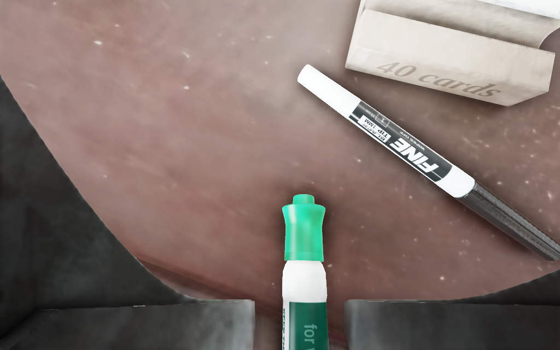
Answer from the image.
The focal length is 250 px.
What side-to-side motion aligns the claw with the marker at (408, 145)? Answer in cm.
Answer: right 4.8 centimeters
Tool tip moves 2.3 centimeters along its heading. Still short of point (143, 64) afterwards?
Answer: yes
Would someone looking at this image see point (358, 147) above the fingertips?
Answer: yes
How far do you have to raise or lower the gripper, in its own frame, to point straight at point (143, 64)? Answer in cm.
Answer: up 9.5 centimeters
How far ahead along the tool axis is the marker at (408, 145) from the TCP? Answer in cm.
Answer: 2.9 centimeters
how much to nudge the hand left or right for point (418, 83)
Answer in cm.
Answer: right 5.8 centimeters
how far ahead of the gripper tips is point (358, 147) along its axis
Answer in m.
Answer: 0.040 meters
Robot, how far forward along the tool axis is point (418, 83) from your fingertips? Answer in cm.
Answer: 4.7 centimeters
